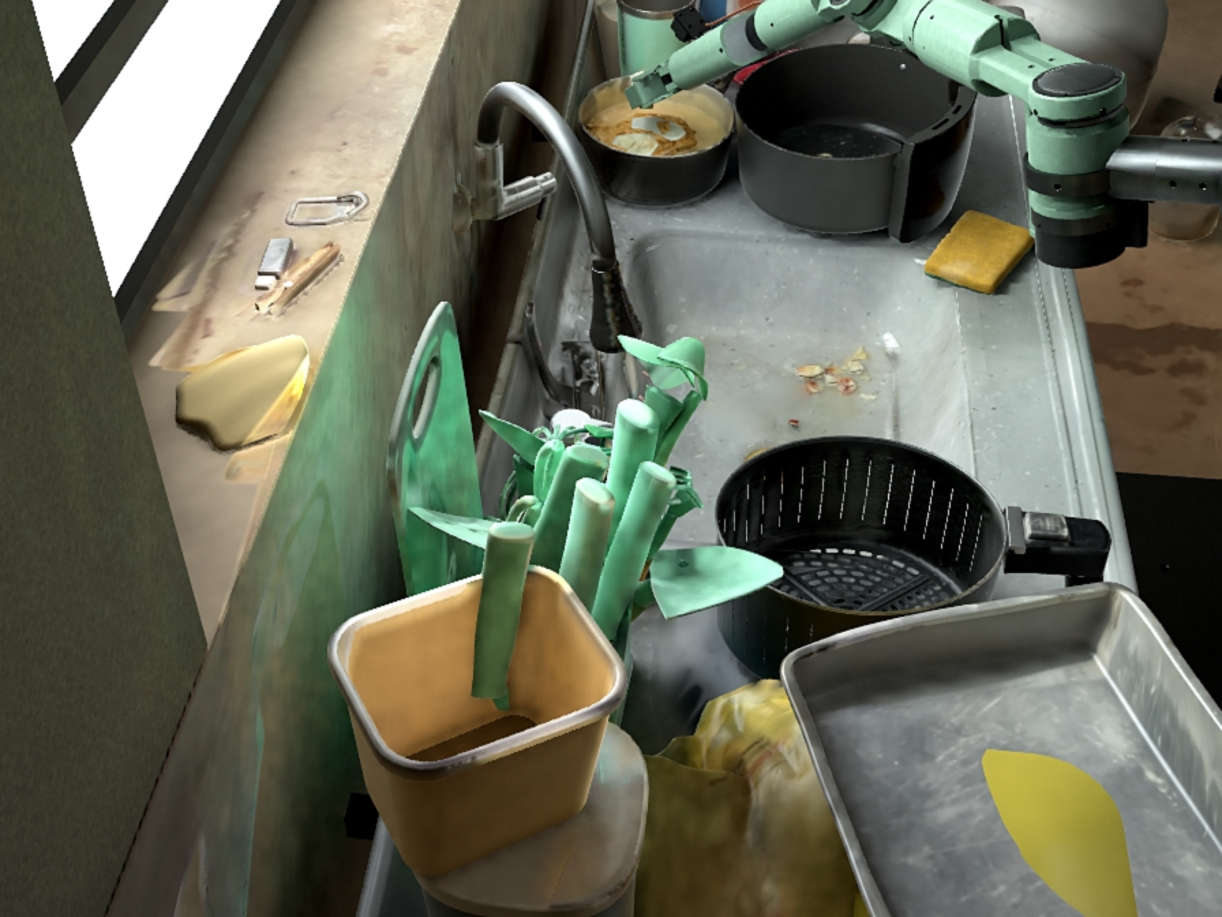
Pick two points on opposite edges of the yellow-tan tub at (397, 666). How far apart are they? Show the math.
Real size ~ 14.9 cm
Edges: (360, 757), (625, 669)
Size in pixels = sqrt((625 - 360)**2 + (757 - 669)**2) = 279 px
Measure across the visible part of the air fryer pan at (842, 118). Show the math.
Real size ~ 23.9 cm
Edges: (736, 120), (969, 149)
Size in pixels = sqrt((969 - 736)**2 + (149 - 120)**2) = 235 px
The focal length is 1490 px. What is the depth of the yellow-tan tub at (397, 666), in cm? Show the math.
Depth = focal length * real size / size in pixels = 1490 * 14.9 / 279 = 79.6 cm
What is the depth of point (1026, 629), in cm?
101.6
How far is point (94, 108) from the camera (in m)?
0.870
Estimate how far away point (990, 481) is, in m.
1.309
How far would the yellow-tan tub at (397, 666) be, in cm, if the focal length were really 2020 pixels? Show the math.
Depth = focal length * real size / size in pixels = 2020 * 14.9 / 279 = 107.9 cm
